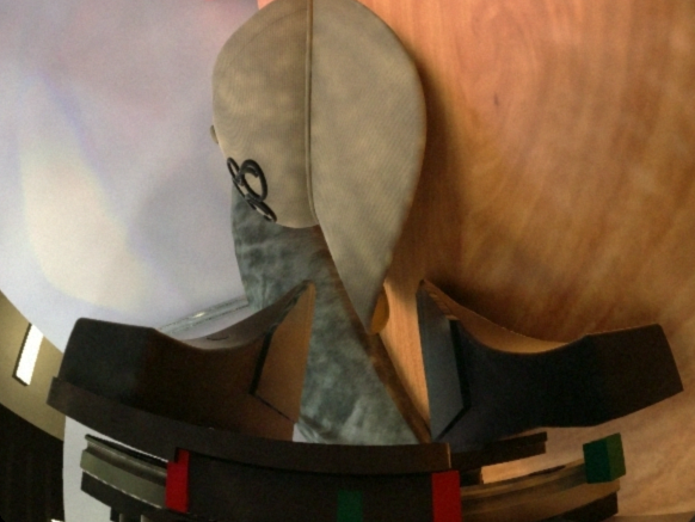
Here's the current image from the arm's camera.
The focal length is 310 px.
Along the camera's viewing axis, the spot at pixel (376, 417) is 253 millimetres out.
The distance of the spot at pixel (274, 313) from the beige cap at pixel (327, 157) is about 65 millimetres.
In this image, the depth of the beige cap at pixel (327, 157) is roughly 119 millimetres.
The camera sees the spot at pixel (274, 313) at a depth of 99 millimetres.
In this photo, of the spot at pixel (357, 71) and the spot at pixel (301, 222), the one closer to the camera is the spot at pixel (357, 71).
